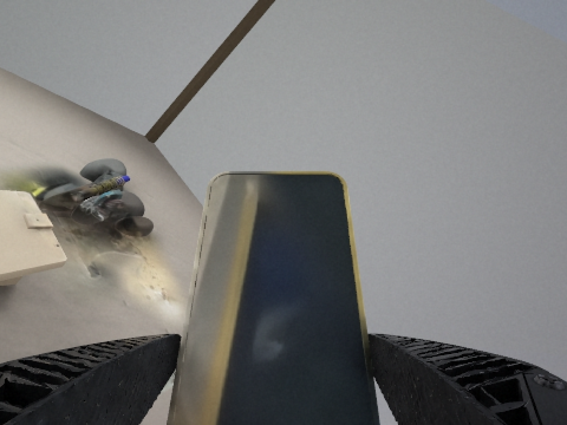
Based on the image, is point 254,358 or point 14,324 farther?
point 14,324

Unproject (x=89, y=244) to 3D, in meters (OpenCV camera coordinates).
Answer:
(-0.963, 0.162, 1.364)

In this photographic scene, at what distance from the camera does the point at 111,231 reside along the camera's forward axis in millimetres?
1555

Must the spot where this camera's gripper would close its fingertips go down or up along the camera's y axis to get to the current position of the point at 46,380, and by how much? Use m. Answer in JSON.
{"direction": "up", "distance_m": 0.017}

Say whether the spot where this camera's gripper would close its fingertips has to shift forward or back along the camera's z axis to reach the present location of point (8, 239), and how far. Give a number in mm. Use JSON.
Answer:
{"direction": "forward", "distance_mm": 738}

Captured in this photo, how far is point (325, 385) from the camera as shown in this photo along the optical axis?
3.83 inches

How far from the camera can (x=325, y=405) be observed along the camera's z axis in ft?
0.310

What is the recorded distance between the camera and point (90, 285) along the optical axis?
120.1cm

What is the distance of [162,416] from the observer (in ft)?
3.320

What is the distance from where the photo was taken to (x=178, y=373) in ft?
0.325

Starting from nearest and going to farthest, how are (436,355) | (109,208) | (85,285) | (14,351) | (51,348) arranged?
1. (436,355)
2. (14,351)
3. (51,348)
4. (85,285)
5. (109,208)

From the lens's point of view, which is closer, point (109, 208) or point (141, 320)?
point (141, 320)

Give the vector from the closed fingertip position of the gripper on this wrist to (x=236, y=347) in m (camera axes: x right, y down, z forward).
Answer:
(-0.014, -0.003, -0.014)

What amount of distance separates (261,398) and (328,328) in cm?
3.4

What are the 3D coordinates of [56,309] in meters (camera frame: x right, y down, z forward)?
(-0.840, 0.361, 1.018)

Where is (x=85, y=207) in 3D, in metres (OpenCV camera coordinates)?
(-1.019, -0.026, 1.419)

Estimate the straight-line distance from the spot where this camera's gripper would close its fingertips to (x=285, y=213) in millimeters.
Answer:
56

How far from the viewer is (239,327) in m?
0.107

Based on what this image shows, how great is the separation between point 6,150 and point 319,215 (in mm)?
1973

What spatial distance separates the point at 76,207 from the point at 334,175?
1735 mm

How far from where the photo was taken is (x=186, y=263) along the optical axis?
1.861 meters

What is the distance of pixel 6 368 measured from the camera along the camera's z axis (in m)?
0.067

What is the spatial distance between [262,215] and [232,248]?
0.071ft

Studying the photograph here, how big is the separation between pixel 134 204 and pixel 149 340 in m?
1.819

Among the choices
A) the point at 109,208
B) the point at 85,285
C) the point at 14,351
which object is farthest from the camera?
the point at 109,208

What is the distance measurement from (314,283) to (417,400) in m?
0.054
